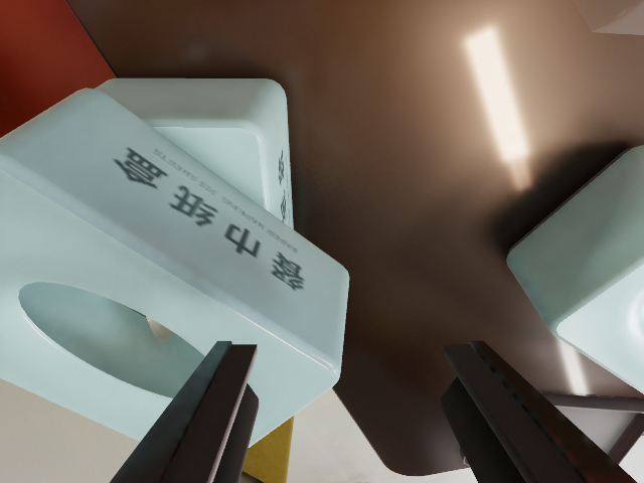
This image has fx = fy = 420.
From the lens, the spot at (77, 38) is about 56.7 cm away.
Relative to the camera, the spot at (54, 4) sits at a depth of 54.6 cm.
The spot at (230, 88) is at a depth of 22.9 cm.
